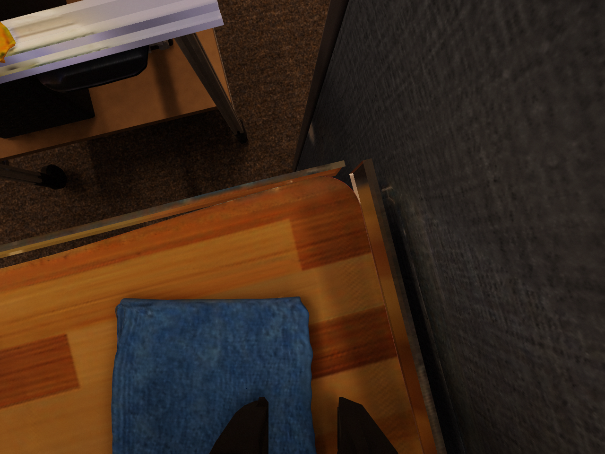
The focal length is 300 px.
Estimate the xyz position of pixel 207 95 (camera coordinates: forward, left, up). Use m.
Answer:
(0.521, 0.166, 0.229)

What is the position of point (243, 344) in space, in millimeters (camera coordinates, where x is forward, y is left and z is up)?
(159, 31, -63)

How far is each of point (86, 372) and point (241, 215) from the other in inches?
4.69

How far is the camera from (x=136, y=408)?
0.15 metres

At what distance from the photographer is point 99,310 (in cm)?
16.3

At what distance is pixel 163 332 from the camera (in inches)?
6.11

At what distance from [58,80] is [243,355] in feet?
0.65

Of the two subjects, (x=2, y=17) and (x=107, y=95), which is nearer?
(x=2, y=17)

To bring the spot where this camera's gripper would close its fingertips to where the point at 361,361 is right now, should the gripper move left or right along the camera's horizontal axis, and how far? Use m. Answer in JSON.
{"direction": "right", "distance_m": 0.033}

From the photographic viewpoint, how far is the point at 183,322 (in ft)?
0.52

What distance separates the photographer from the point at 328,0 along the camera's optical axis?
27.62 inches

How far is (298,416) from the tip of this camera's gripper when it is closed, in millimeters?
26

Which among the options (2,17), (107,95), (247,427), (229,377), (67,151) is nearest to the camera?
(247,427)

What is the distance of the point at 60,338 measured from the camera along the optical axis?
0.16 meters

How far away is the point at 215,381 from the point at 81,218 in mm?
703

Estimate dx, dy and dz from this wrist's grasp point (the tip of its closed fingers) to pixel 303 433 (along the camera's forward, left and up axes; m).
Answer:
(0.023, 0.000, -0.019)

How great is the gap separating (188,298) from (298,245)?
67 millimetres

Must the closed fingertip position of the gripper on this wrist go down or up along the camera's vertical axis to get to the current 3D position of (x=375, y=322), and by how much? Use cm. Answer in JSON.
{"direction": "up", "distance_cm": 3.7}

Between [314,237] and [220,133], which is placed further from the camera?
[220,133]

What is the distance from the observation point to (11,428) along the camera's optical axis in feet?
0.53

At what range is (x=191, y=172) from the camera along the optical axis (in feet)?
2.26

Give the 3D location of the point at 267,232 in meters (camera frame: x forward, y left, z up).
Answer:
(0.165, 0.019, -0.003)

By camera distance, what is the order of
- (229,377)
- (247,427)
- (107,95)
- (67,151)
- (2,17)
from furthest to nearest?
(67,151) → (107,95) → (2,17) → (229,377) → (247,427)

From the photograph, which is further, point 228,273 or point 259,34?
point 259,34

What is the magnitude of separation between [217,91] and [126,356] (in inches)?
15.54

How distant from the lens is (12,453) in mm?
161

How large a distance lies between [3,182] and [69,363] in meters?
0.78
